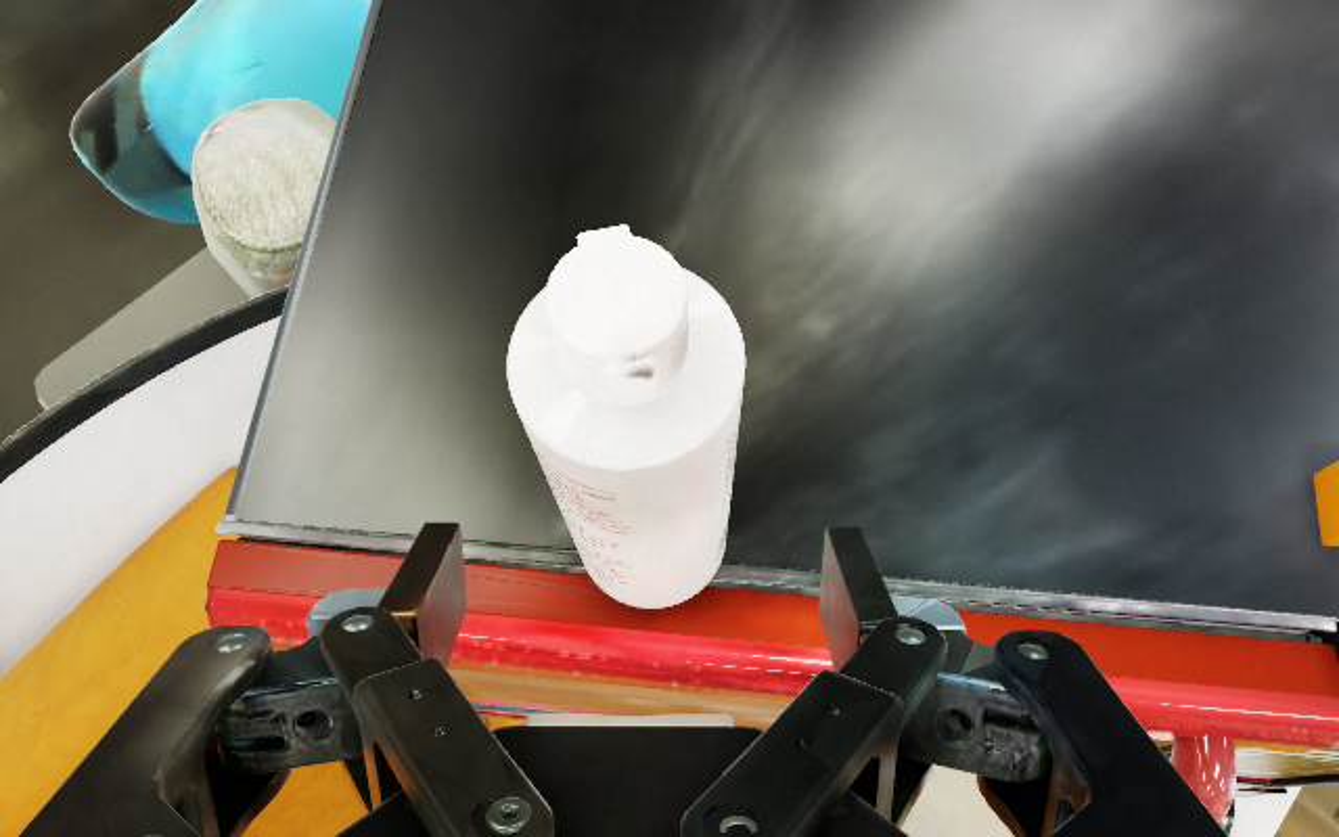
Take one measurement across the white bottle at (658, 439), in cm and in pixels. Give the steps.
Physical span: about 4.4 cm
Opposite edges: (537, 456), (738, 428)
Apparent span = sqrt((738 - 537)^2 + (456 - 428)^2) = 203 px
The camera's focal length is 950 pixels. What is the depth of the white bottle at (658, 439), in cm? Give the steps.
Depth = focal length * physical span / apparent span = 950 * 4.4 / 203 = 20.6 cm
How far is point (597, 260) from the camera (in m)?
0.175
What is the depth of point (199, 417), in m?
0.816
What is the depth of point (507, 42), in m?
0.416
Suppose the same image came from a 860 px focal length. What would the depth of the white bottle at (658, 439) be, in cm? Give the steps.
Depth = focal length * physical span / apparent span = 860 * 4.4 / 203 = 18.6 cm
